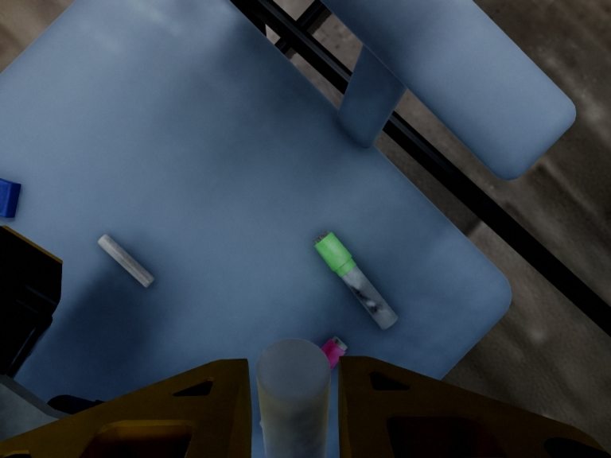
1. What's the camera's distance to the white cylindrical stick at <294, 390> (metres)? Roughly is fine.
0.08 metres
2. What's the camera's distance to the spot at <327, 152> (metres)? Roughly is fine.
0.50 metres
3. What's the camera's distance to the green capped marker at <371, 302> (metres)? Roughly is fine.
0.48 metres
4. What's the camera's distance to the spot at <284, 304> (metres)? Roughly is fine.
0.50 metres
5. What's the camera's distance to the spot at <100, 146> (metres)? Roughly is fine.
0.49 metres
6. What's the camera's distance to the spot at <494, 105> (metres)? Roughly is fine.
0.32 metres
